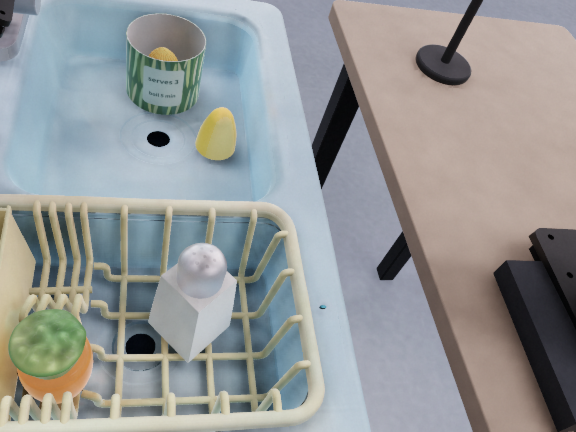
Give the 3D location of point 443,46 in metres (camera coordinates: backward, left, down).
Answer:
(-0.707, -0.200, -0.219)

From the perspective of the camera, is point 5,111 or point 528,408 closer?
point 5,111

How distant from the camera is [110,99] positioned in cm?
44.1

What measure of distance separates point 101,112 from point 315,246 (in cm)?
22.0

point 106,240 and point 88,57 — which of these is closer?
point 106,240

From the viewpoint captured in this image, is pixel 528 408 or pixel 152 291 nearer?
pixel 152 291

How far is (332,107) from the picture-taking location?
2.751 ft

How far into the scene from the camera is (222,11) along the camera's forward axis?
0.461m

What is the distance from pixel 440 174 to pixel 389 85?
0.457 feet

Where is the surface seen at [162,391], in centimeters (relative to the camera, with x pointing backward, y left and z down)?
(-30.1, 7.1, 9.9)

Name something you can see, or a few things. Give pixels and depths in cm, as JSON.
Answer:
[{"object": "green can", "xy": [149, 87], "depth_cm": 42.1}, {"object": "orange green toy", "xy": [61, 341], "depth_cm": 24.2}, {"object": "white container", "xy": [193, 316], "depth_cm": 27.8}]

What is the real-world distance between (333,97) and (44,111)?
518mm

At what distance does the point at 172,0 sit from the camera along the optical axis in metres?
0.452

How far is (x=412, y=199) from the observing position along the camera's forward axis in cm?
53.8

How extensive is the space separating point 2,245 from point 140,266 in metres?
0.095

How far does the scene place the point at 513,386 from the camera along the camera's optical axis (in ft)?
1.435

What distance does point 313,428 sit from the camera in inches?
10.36

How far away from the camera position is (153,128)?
43.6 cm
